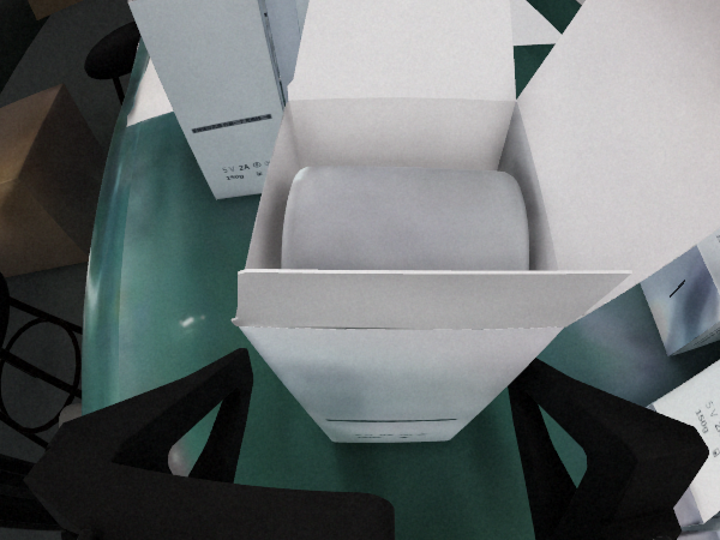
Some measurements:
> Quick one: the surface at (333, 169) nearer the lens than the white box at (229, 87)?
Yes.
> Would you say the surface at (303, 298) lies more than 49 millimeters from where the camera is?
Yes.
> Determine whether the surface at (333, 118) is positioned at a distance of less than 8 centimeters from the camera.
No.
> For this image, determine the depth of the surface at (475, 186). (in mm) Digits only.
107
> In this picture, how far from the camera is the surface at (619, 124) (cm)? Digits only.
7.3
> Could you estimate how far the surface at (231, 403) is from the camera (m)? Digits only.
0.134
